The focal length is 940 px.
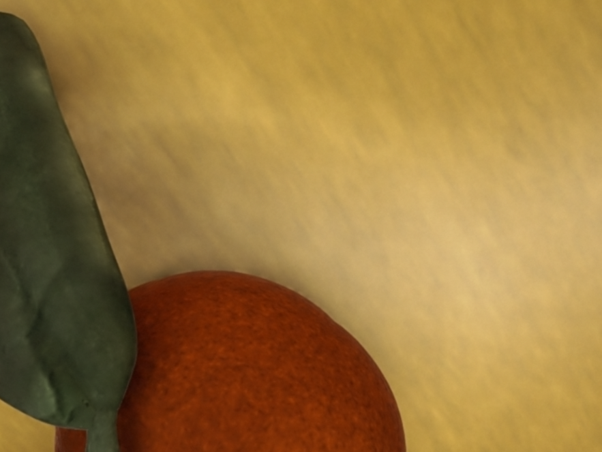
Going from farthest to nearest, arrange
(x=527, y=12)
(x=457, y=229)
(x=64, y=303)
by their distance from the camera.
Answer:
(x=457, y=229), (x=527, y=12), (x=64, y=303)

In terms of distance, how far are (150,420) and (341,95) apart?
0.273ft

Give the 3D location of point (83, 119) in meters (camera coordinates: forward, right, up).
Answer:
(0.212, -0.050, 0.024)

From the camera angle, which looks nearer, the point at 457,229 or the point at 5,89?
the point at 5,89

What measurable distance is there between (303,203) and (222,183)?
0.020m

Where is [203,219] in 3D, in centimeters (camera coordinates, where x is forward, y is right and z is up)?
(22.5, -2.3, 0.1)

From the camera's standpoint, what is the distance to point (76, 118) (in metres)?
0.212

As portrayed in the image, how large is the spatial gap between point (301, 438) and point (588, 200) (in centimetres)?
9.4

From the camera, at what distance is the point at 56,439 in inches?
7.96

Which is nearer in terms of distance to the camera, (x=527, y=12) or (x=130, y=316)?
(x=130, y=316)

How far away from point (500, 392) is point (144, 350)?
0.353 ft

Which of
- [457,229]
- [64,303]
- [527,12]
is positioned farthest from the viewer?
[457,229]

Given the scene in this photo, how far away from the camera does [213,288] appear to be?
196 mm

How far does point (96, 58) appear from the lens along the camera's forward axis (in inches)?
8.11

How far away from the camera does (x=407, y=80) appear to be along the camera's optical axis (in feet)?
0.692

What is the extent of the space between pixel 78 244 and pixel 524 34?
10.7cm

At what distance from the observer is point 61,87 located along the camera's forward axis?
20.9 cm

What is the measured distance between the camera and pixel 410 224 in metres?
0.228

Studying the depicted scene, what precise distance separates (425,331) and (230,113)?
0.076 meters

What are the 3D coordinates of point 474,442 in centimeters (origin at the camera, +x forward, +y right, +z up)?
(25.9, 4.7, -5.9)

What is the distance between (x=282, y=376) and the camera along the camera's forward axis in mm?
182

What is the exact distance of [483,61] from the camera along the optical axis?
210 millimetres

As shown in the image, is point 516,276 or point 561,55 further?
point 516,276
